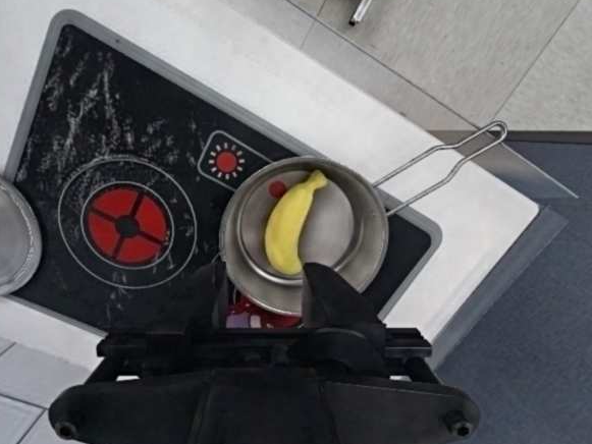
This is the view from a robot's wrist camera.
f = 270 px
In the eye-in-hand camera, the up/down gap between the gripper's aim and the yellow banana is 2.6 cm up.
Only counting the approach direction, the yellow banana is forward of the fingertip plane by 4.1 cm.
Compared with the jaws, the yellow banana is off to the right.
